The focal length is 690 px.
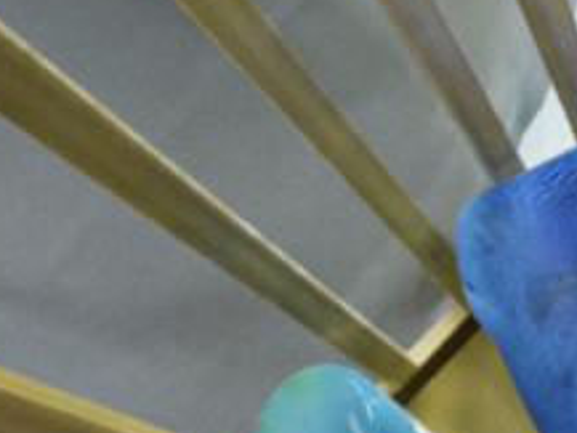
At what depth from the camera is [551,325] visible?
25.8cm

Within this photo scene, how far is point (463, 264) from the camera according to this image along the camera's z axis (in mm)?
288

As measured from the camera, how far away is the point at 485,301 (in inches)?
11.12

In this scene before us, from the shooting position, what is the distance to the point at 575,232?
0.264 meters

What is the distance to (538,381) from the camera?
10.25 inches

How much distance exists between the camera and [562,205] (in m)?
0.272
